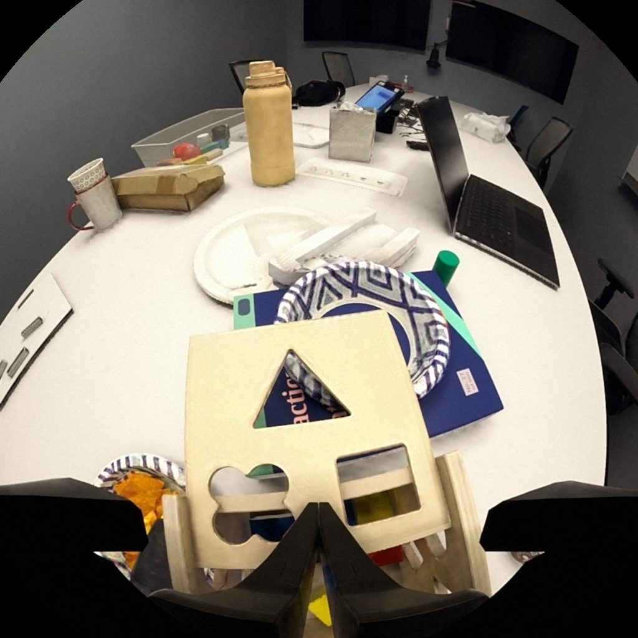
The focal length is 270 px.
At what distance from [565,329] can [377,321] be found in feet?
1.293

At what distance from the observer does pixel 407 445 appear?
0.387 feet

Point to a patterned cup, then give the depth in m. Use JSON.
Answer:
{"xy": [83, 181], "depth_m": 0.349}

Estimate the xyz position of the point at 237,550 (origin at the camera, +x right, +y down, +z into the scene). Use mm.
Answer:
(-36, 103, 87)

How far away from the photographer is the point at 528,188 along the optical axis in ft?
2.073

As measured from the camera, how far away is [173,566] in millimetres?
71

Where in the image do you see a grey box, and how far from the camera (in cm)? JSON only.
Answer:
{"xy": [344, 129], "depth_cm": 53.5}

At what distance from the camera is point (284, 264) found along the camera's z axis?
0.925 ft

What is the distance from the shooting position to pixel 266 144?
43.7 cm

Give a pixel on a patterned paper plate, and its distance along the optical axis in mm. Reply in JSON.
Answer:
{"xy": [434, 359], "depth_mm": 203}

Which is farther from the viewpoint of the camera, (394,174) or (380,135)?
(380,135)

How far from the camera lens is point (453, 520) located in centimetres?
9.2

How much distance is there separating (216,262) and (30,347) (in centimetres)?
36.8

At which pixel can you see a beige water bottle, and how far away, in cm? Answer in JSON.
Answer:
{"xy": [275, 103], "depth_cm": 37.3}

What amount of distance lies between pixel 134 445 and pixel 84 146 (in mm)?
1813

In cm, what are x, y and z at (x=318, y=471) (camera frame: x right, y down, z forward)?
(0.0, 7.0, 11.2)

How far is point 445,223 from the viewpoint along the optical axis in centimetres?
45.1

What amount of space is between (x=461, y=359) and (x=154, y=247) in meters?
0.487

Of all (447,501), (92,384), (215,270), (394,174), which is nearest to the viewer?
(447,501)

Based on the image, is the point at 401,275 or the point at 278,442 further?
the point at 401,275

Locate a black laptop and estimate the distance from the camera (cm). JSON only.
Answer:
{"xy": [514, 241], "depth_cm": 41.5}

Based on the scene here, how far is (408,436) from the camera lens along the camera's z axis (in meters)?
0.121
